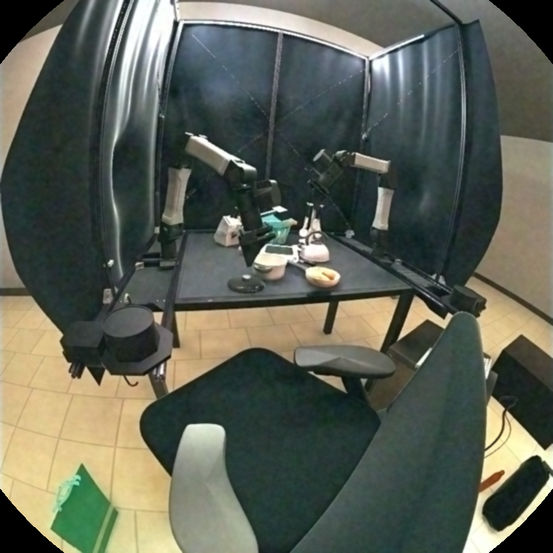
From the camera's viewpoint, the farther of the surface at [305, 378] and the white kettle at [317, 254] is the white kettle at [317, 254].
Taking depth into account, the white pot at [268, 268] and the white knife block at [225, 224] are 0.41 meters apart.
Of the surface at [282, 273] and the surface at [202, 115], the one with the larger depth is the surface at [202, 115].
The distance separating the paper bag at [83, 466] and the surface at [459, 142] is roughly 1.80 meters.
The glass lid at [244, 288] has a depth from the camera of 0.68 meters.
